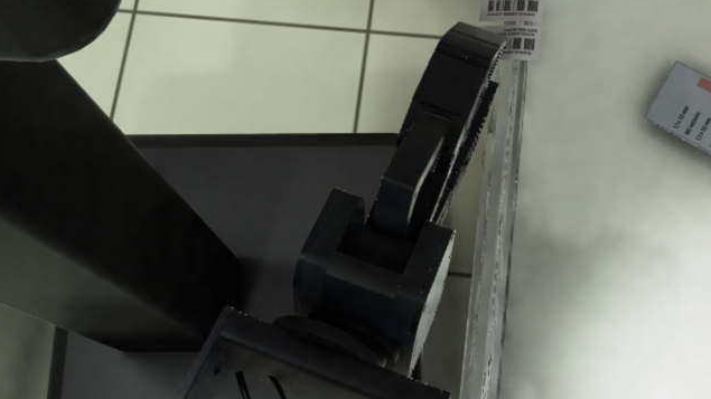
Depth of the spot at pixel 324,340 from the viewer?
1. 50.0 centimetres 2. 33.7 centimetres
2. 33.7 centimetres
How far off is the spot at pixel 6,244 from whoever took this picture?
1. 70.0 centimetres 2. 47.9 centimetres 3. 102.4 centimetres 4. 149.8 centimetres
1. 70.0 centimetres
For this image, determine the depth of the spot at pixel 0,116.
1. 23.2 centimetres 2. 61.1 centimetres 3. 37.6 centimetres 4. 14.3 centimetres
2. 61.1 centimetres
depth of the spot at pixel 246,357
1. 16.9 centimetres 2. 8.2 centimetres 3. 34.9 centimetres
3. 34.9 centimetres
